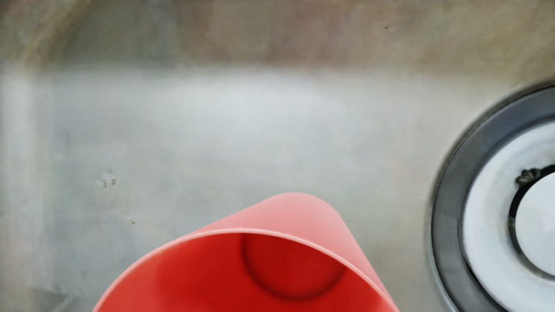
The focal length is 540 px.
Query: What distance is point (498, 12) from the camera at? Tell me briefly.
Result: About 31.4 centimetres from the camera.
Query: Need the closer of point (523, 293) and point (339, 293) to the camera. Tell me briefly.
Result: I'd say point (339, 293).
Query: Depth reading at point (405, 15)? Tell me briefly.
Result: Estimated at 32.2 centimetres.
